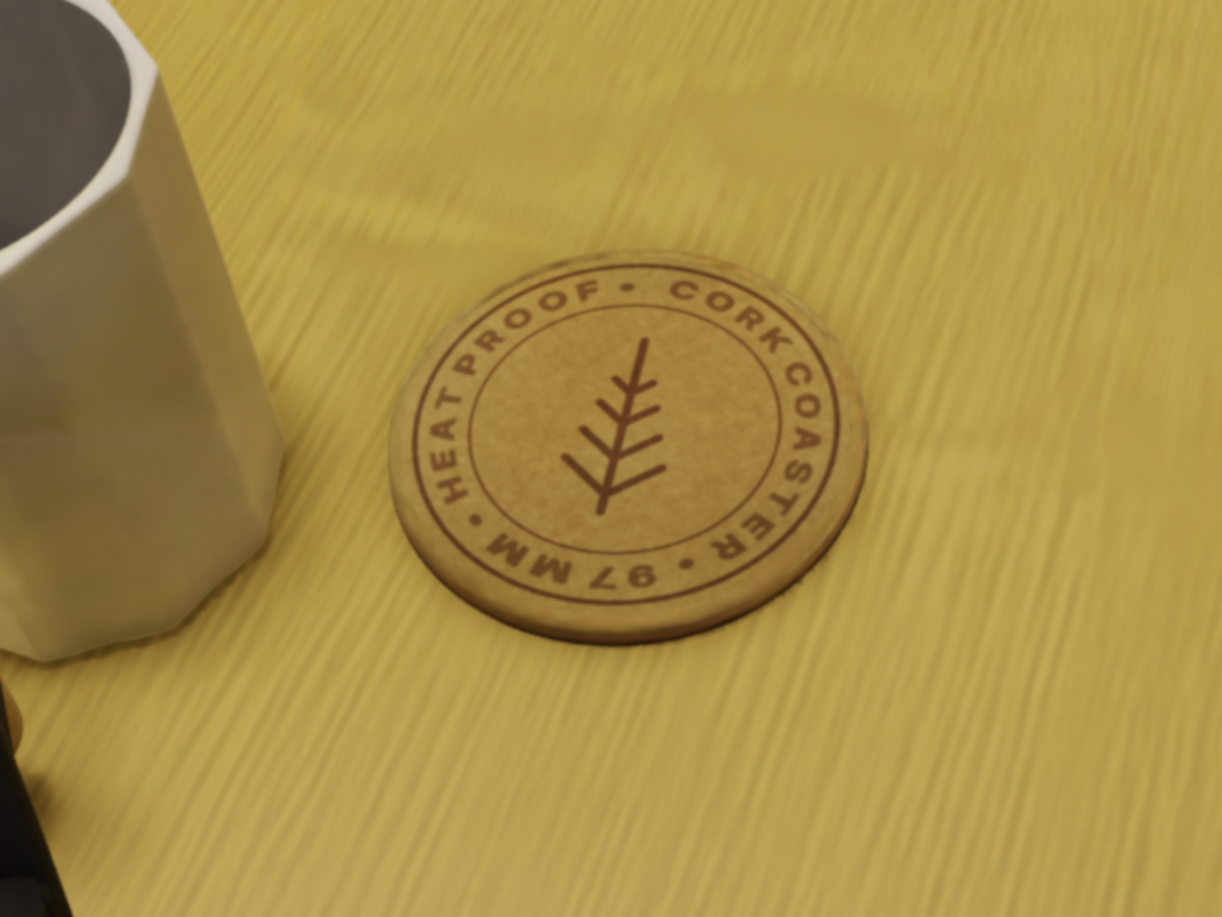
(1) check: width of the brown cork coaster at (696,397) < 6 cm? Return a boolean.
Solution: False
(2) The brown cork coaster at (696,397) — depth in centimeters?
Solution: 39.3
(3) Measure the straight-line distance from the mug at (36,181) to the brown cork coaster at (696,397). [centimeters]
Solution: 13.9
